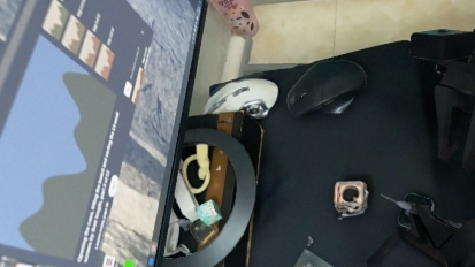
Q1. Jaw opening for the black computer mouse?
A1. 11.5 centimetres.

Q2. Estimate how far from the lens the pink tall cup is.
A2. 98.8 centimetres.

